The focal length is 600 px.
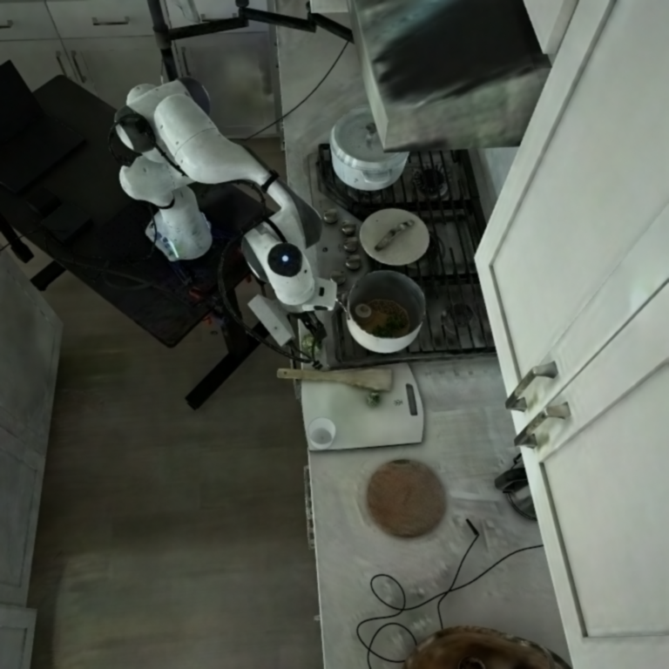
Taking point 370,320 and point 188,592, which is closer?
point 370,320

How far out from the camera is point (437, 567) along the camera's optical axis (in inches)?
54.13

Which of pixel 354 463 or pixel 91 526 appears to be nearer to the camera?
pixel 354 463

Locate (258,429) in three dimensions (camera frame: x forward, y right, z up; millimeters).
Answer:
(2490, -317, -393)

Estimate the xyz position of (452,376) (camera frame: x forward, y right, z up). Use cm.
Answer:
(159.7, 31.5, -11.3)

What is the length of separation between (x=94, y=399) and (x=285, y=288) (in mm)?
1652

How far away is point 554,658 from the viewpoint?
121.3 cm

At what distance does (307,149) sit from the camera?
1958mm

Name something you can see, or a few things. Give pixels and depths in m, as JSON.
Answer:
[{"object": "white cutting board", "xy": [363, 429], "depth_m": 1.513}, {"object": "hob grate", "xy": [346, 195], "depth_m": 1.813}, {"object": "light blue pot", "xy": [369, 184], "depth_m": 1.776}, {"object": "round brown trivet", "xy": [400, 514], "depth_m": 1.420}, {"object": "saucepan", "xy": [378, 287], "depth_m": 1.619}, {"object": "white lid", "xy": [395, 236], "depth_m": 1.732}]

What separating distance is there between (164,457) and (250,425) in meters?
0.367

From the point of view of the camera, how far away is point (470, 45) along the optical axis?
0.853 m

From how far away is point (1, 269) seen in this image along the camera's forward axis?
203.2 centimetres

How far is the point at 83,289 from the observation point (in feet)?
9.104

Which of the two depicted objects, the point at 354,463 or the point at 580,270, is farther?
the point at 354,463

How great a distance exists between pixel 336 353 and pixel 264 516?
100.6 centimetres

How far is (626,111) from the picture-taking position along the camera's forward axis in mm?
617

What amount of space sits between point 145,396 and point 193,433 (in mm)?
271

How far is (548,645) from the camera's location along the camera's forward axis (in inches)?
51.47
